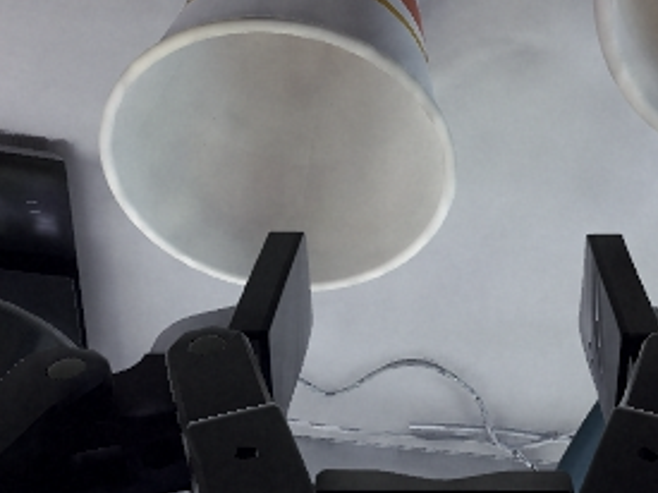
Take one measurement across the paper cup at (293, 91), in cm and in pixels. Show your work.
True size: about 8.3 cm
Endpoints: (184, 6), (447, 212)
Apparent size = sqrt((447 - 184)^2 + (212 - 6)^2) = 334 px
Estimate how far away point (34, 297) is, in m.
0.383
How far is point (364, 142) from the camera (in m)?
0.284
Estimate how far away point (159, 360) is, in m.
0.134
